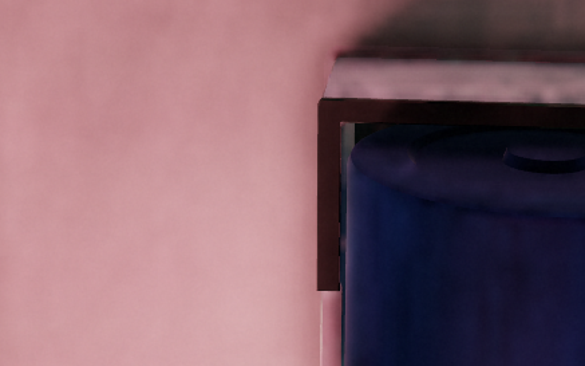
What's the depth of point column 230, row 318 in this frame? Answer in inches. 5.3 inches
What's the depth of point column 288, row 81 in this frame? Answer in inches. 4.9 inches
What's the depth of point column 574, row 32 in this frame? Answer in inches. 4.8 inches
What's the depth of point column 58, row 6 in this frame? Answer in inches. 4.9 inches
